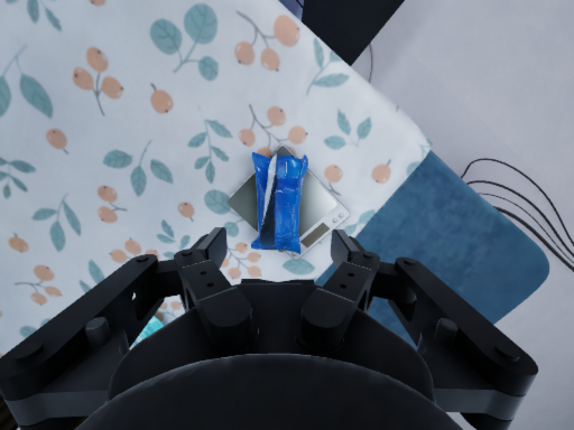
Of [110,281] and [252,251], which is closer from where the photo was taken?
[110,281]

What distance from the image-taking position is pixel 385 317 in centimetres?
33.4

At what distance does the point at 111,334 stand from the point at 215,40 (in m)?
0.269

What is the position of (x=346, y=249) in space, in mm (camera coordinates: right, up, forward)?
(34, -19, 118)

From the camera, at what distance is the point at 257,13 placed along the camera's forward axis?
0.213m

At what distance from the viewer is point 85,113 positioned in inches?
9.37

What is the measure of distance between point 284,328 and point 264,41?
0.882ft

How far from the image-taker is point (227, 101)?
237 mm

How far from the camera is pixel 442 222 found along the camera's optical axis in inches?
11.27

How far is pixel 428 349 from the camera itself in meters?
0.066

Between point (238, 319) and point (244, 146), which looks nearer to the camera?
point (238, 319)

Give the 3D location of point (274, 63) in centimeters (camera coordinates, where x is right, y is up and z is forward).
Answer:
(-1.4, 16.4, 22.6)

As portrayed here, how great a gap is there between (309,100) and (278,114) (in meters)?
0.039

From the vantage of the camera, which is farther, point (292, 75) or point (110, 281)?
point (292, 75)

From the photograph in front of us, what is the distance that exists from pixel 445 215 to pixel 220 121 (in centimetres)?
31.4

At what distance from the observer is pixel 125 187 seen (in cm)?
26.4

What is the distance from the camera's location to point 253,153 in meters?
0.225
